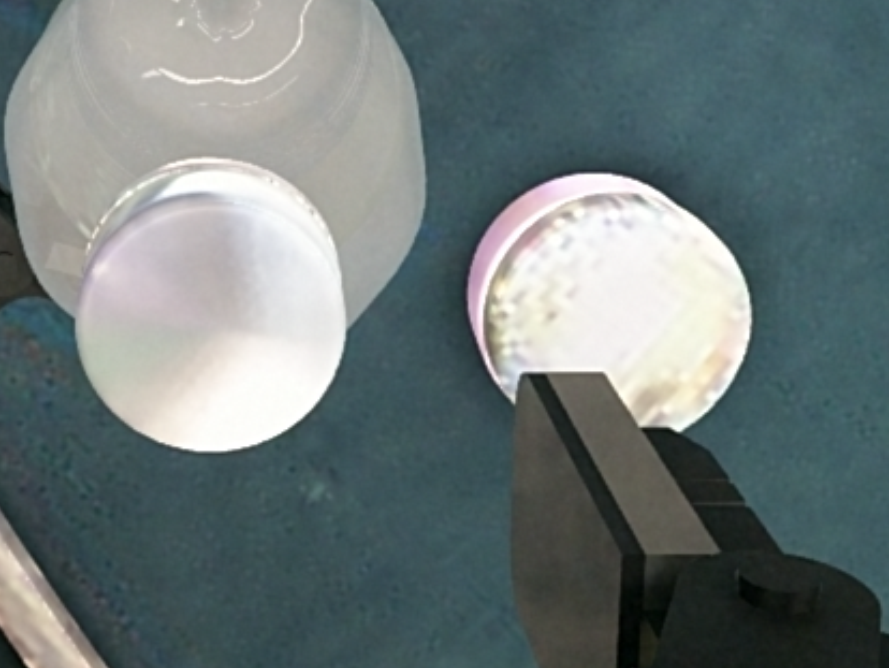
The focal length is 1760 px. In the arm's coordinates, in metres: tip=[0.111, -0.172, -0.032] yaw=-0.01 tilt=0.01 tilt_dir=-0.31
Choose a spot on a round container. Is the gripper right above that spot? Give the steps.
Round container: pixel (531, 205)
Going straight down, the gripper lands at: (208, 324)
Gap right in the picture ≈ 0.078 m
Gap up in the picture ≈ -0.048 m (as if seen from straight overhead; perspective puts the point's pixel above the landing spot)
Picture right, in the arm's axes = (cos(yaw), sin(yaw)) = (cos(-0.01), sin(-0.01)) = (1.000, -0.010)
Picture up, in the arm's axes = (-sin(yaw), cos(yaw)) = (0.010, 1.000)
Move = gap right * picture right + gap up * picture up = 0.078 * (1.000, -0.010) + (-0.048) * (0.010, 1.000) = (0.078, -0.049) m
Target = tip + move = (0.111, -0.172) + (0.078, -0.049) = (0.189, -0.221) m
Distance to move = sqrt(0.078^2 + (-0.049)^2) = 0.092 m
Lined up (within 0.02 m)? 0.092 >= 0.02, so no
